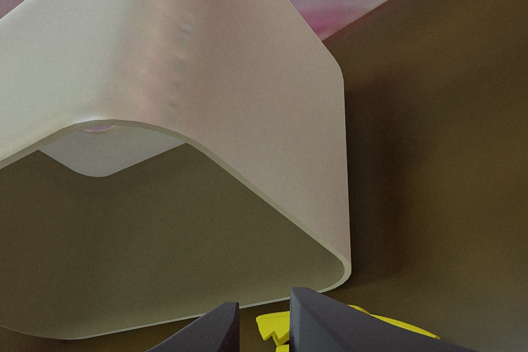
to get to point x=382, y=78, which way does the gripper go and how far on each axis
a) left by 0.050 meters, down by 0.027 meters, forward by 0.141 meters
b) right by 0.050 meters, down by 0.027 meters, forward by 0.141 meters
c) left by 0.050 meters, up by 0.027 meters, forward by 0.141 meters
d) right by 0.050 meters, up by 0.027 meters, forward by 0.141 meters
d)
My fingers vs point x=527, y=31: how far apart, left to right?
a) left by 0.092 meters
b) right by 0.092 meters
b)
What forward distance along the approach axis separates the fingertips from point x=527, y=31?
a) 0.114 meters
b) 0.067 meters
a)
